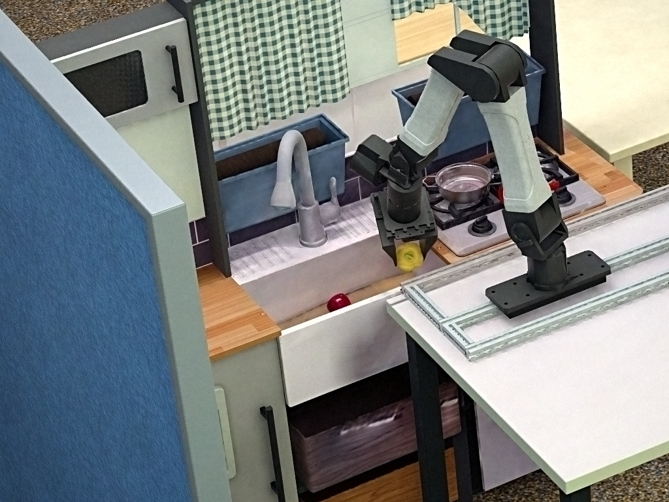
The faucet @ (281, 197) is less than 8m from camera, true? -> yes
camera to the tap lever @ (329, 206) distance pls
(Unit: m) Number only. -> 4.31
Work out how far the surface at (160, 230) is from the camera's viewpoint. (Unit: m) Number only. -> 2.93
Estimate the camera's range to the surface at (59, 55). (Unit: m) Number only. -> 3.94
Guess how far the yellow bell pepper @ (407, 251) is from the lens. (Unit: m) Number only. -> 4.24
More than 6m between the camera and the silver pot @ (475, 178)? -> no
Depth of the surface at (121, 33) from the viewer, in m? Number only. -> 3.99
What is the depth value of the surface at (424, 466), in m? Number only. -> 4.23
